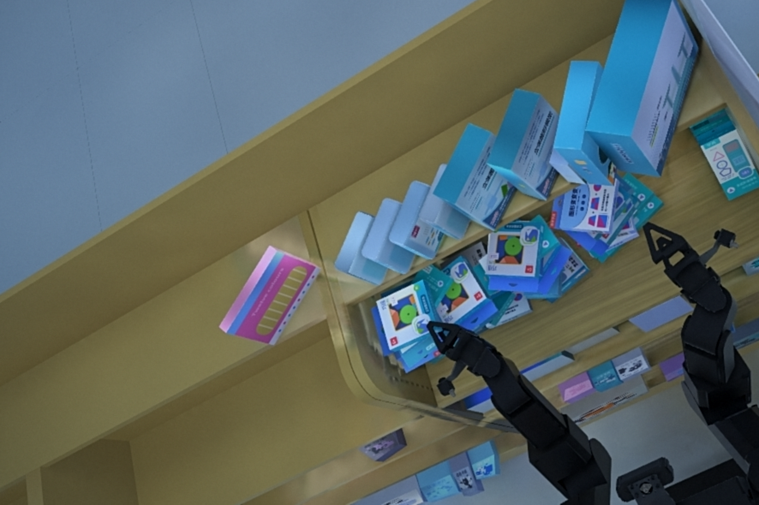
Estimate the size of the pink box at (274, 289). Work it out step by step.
Physical span ~ 20.6 cm
Opposite edges: (245, 338), (295, 256)
Span in pixels = sqrt((295 - 245)**2 + (338 - 256)**2) = 96 px
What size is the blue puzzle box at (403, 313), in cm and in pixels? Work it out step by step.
Physical span ~ 11.8 cm
Opposite edges: (394, 292), (416, 342)
Span in pixels = sqrt((416 - 394)**2 + (342 - 292)**2) = 55 px
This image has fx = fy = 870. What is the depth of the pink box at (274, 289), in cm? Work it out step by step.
Depth = focal length * physical span / span in pixels = 870 * 20.6 / 96 = 186.7 cm
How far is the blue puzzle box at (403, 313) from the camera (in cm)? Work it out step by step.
Depth = focal length * physical span / span in pixels = 870 * 11.8 / 55 = 186.7 cm
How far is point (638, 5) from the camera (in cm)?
156.3
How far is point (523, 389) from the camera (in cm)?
171.2
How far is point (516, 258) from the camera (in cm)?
187.1
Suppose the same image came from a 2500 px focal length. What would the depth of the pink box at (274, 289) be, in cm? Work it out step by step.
Depth = focal length * physical span / span in pixels = 2500 * 20.6 / 96 = 536.5 cm
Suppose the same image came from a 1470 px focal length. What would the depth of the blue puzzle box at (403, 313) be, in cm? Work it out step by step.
Depth = focal length * physical span / span in pixels = 1470 * 11.8 / 55 = 315.4 cm
